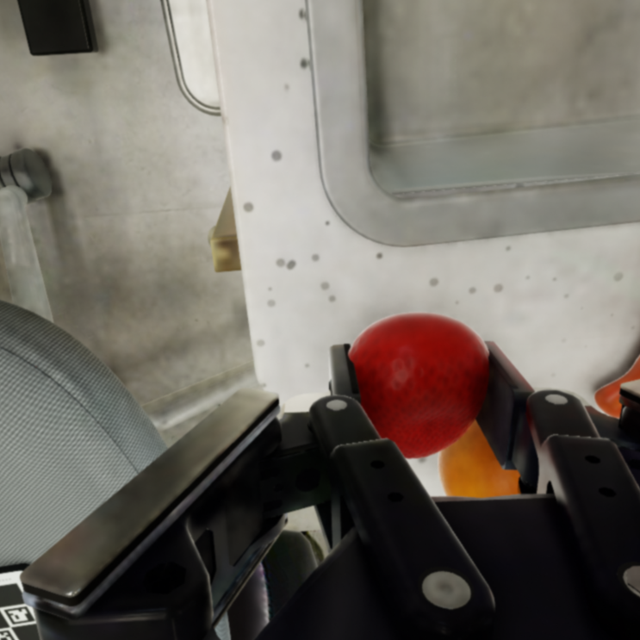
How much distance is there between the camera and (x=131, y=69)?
65.8 centimetres

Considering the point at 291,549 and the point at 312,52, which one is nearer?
the point at 312,52

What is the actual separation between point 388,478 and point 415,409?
60 mm

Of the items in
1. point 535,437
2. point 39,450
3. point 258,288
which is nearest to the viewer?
point 535,437

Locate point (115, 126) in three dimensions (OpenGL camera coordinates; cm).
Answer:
(-25.1, 23.8, -68.2)

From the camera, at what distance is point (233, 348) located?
0.820m

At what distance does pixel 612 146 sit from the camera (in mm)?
203

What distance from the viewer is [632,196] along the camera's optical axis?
0.176 metres

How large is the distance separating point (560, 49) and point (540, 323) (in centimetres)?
11.3

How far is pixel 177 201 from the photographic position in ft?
2.381

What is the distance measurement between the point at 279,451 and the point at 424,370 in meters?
0.046

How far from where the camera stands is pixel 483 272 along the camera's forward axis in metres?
0.184

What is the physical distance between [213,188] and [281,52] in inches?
23.33

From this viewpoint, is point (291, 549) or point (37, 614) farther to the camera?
point (291, 549)

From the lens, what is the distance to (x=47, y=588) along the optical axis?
7.1 cm

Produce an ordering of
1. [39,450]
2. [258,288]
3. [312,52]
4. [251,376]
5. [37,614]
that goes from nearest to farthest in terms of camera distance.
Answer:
1. [37,614]
2. [312,52]
3. [258,288]
4. [39,450]
5. [251,376]

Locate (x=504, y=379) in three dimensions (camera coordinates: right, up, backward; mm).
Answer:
(46, -15, -141)

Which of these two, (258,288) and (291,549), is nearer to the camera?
(258,288)

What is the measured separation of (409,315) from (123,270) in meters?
0.674

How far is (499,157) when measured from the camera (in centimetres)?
20.2

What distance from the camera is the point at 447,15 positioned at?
0.212 metres

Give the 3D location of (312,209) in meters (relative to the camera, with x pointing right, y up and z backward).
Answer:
(-0.002, 0.034, -0.171)

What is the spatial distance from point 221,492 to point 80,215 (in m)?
0.708
